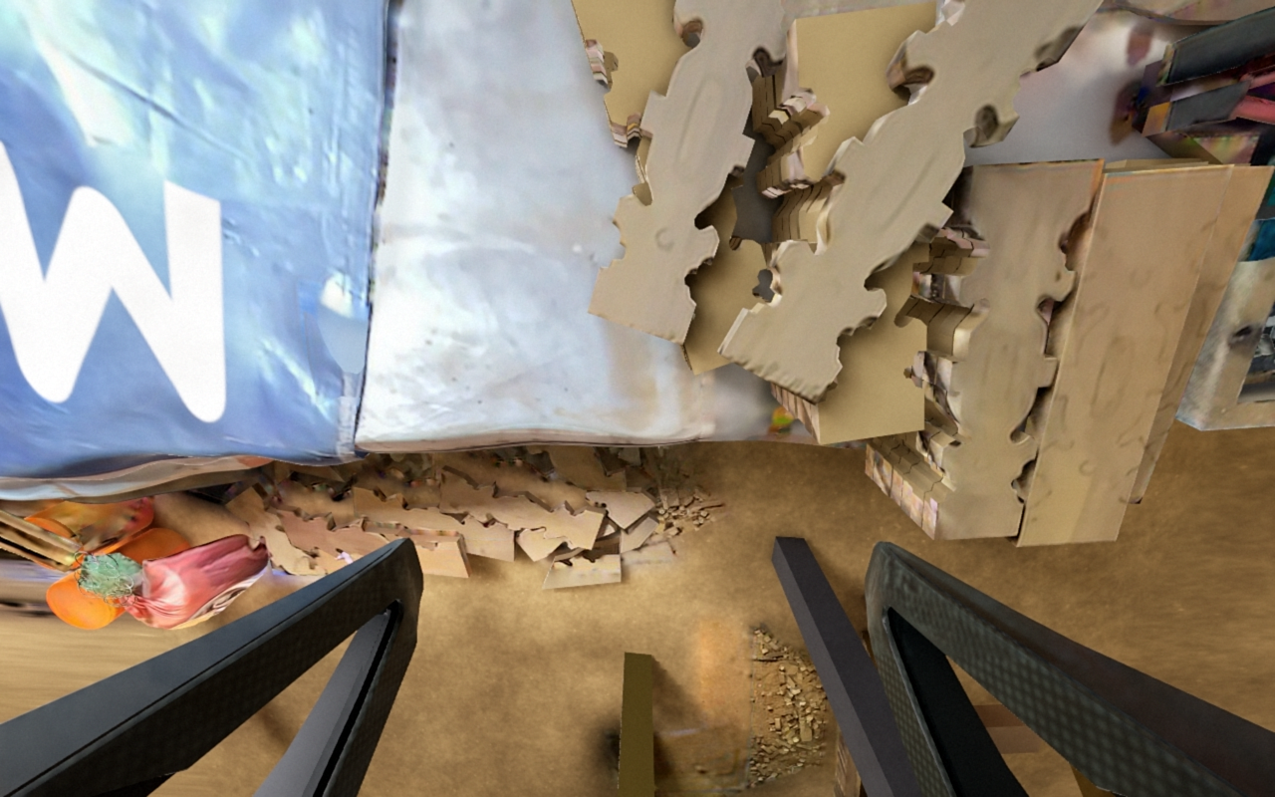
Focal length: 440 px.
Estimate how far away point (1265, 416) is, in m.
0.33
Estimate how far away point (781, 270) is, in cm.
23.5
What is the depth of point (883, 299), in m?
0.24
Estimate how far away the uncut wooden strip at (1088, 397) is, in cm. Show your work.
Physical span ≈ 23.2 cm
Opposite edges: (1042, 545), (1161, 169)
Span in pixels = √((1161 − 1042)² + (545 − 169)²) = 394 px
Distance = focal length × physical span / span in pixels = 440 × 23.2 / 394 = 25.9 cm
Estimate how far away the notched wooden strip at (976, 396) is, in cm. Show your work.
Physical span ≈ 23.1 cm
Opposite edges: (944, 539), (1031, 162)
Span in pixels = √((1031 − 944)² + (539 − 162)²) = 387 px
Distance = focal length × physical span / span in pixels = 440 × 23.1 / 387 = 26.3 cm
